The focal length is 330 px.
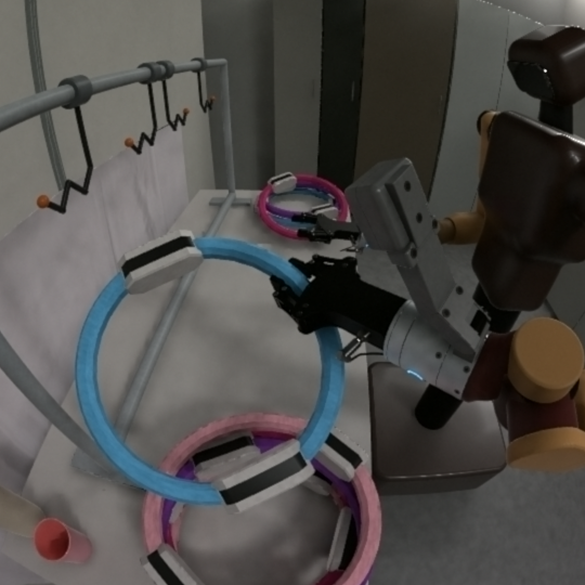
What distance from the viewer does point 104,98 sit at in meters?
0.873

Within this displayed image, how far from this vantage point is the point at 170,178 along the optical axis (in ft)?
3.532

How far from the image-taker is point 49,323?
536mm

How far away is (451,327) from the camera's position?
188mm

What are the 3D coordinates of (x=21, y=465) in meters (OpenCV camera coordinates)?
(-0.526, 0.338, 0.415)

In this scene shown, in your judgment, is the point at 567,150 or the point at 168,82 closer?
the point at 567,150

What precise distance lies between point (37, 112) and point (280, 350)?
1.844 feet

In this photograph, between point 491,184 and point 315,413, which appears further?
point 491,184

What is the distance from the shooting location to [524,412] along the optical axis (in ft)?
0.562

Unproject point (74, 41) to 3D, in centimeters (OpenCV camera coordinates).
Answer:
(-65.1, -78.3, 63.0)

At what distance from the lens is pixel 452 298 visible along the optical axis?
0.193m

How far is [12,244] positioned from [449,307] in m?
0.632

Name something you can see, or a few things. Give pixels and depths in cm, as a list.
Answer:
- blue ring (180, 256): 32.6 cm
- pink cup (74, 549): 26.7 cm
- dark pink ring (282, 180): 101.8 cm
- light pink ring (333, 452): 35.8 cm

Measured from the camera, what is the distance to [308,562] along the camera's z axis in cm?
34.3

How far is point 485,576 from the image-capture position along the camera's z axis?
72.3cm

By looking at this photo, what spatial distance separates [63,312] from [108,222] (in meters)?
0.269

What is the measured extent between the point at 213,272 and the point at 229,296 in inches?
4.16

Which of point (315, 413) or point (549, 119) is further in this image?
point (549, 119)
